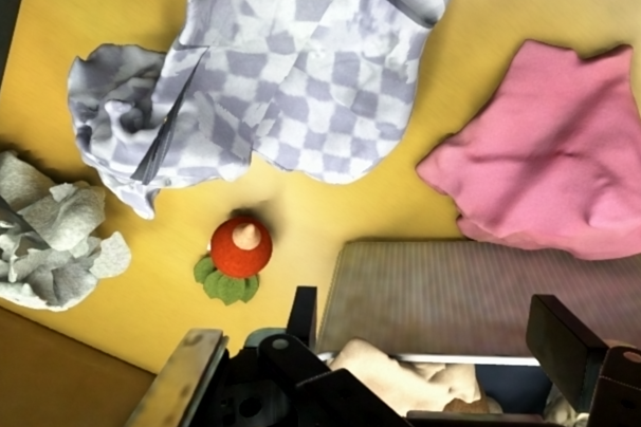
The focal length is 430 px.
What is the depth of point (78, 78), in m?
0.28
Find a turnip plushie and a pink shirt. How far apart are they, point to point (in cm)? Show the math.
Turnip plushie: at (241, 240), depth ≈ 41.5 cm
Pink shirt: at (571, 158), depth ≈ 33.2 cm
Difference across the image ≈ 28.4 cm
Depth difference = 41.5 - 33.2 = 8.3 cm
Total distance = √(difference across the image² + depth difference²) = √(28.4² + 8.3²) = 29.6 cm
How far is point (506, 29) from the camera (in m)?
0.34
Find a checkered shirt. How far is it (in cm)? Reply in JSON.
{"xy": [309, 22], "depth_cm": 27.2}
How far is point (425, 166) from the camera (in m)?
0.40
